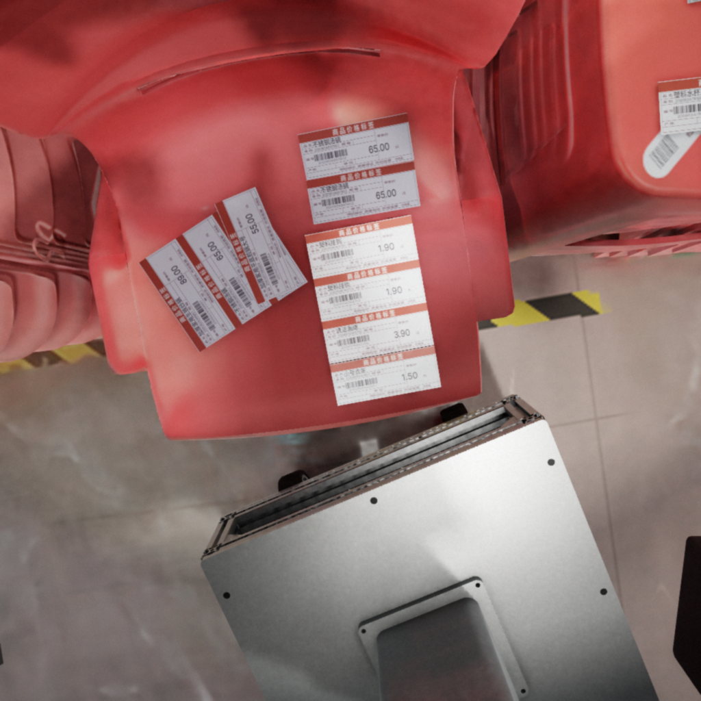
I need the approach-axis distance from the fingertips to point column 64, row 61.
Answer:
373mm
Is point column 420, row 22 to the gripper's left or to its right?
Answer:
right
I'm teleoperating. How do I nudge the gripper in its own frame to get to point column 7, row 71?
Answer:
left 194mm, up 120mm and forward 333mm
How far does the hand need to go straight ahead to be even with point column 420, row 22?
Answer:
408mm
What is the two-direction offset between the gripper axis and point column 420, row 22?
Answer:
right 48mm and up 161mm
